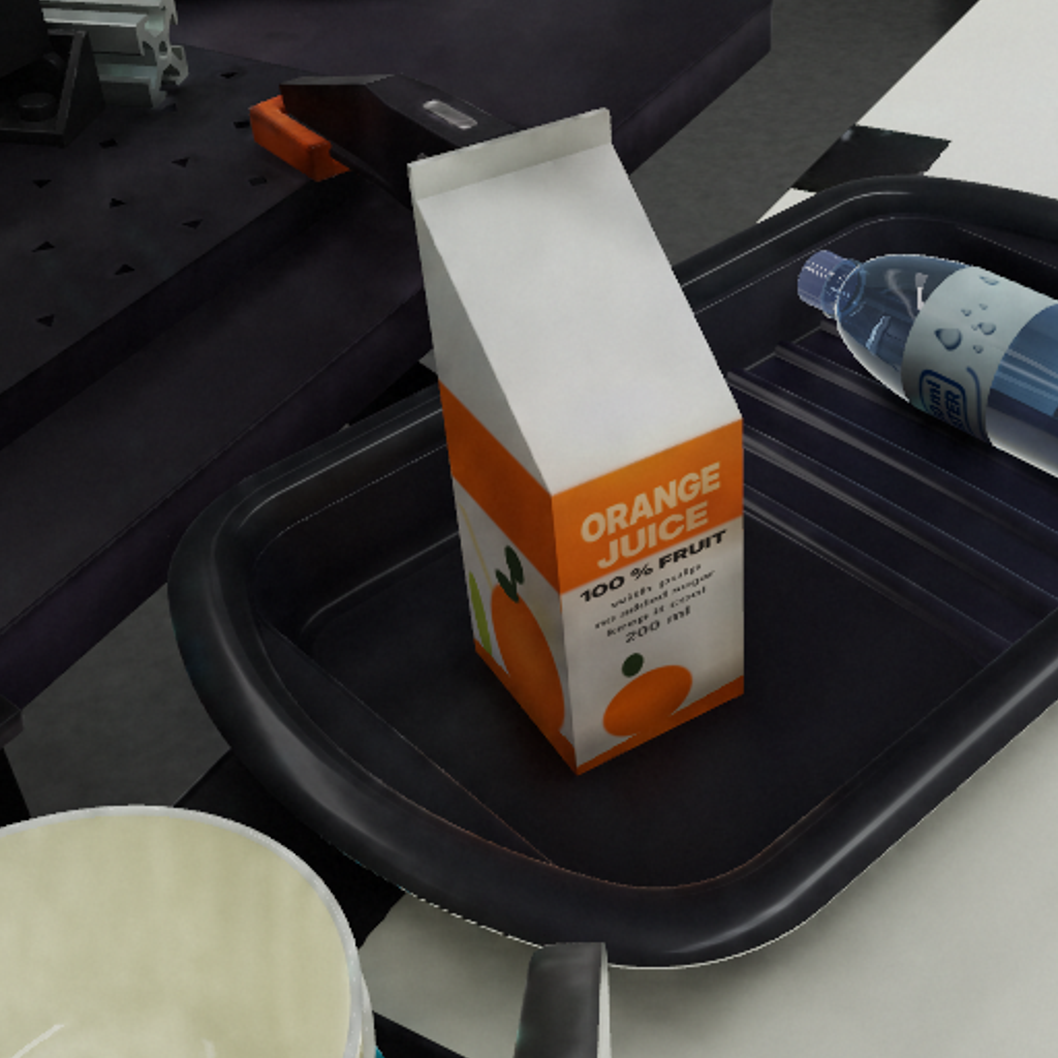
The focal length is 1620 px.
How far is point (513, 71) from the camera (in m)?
0.515
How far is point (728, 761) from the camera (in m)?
0.300
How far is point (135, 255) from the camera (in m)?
0.397
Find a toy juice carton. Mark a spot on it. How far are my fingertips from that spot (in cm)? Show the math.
Where the fingertips would meet: pixel (958, 990), depth ~ 16.1 cm
Toy juice carton: pixel (573, 616), depth ~ 27.5 cm
Ahead = object depth - fingertip depth = 27.5 - 16.1 = 11.4 cm
Right of the fingertips ~ -5.0 cm
Down from the fingertips ~ -2.5 cm
Total distance = sqrt(ahead**2 + right**2 + down**2) = sqrt(11.4**2 + (-5.0)**2 + (-2.5)**2) = 12.7 cm
